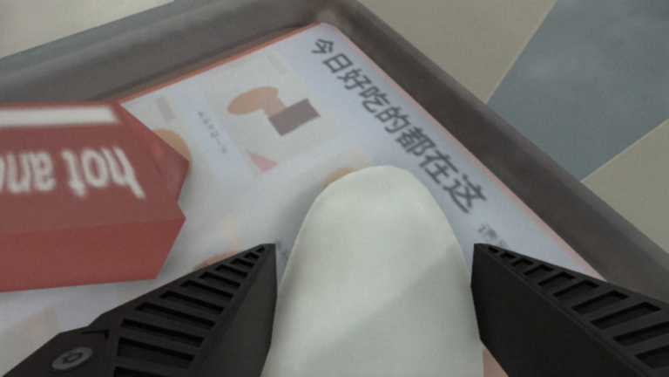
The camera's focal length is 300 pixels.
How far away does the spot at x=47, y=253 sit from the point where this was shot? Approximately 9.9cm.
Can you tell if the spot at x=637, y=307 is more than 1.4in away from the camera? Yes.
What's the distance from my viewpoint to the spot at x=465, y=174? Approximately 14.2cm.
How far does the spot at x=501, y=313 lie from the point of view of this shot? Approximately 7.8cm.
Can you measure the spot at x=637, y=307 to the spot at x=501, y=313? Approximately 2.6cm.
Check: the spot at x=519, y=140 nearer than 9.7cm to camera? No.
